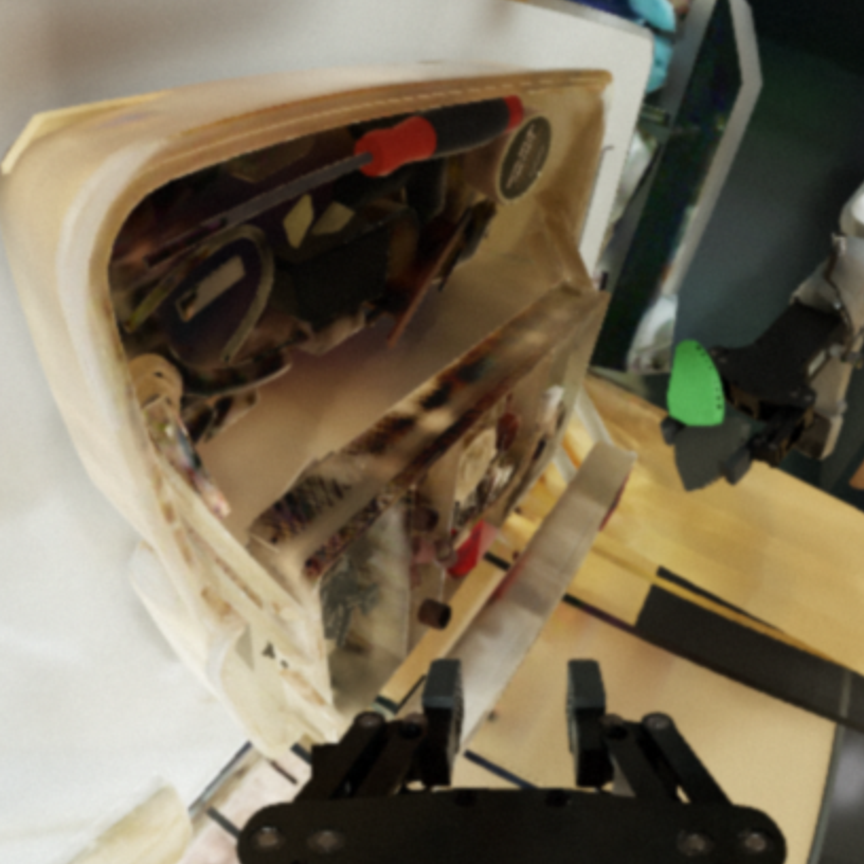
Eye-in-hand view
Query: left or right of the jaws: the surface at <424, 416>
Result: left
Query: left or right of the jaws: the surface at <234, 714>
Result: left
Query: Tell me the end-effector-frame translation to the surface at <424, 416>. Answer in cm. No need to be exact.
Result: left 4 cm / up 6 cm / forward 12 cm
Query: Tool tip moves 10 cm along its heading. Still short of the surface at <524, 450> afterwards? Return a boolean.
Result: true
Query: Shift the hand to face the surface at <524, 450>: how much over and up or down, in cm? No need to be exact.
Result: right 0 cm / up 2 cm
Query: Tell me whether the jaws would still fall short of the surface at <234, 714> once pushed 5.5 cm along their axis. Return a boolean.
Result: true
